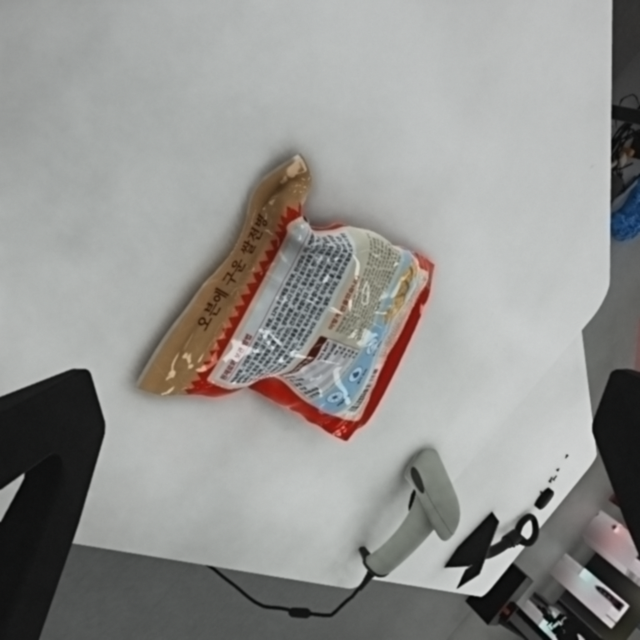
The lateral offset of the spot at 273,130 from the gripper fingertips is 3.2 centimeters left.
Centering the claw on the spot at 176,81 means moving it 7.4 centimeters left and 3.5 centimeters up.
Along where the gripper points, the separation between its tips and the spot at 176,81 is 19.3 centimeters.
